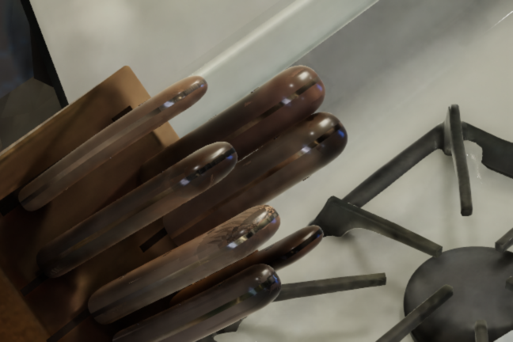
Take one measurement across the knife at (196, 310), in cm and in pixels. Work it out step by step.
True span ≈ 1.8 cm
Edge pixels: (190, 297), (208, 334)
Span in pixels = √((208 − 190)² + (334 − 297)²) = 41 px
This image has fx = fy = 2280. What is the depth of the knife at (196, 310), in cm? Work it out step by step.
Distance from the camera = focal length × true span ÷ span in pixels = 2280 × 1.8 ÷ 41 = 100.1 cm
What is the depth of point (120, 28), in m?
1.187
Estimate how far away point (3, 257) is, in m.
0.991
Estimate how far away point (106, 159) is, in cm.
95.4
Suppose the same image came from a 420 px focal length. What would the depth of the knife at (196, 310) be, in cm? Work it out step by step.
Distance from the camera = focal length × true span ÷ span in pixels = 420 × 1.8 ÷ 41 = 18.4 cm
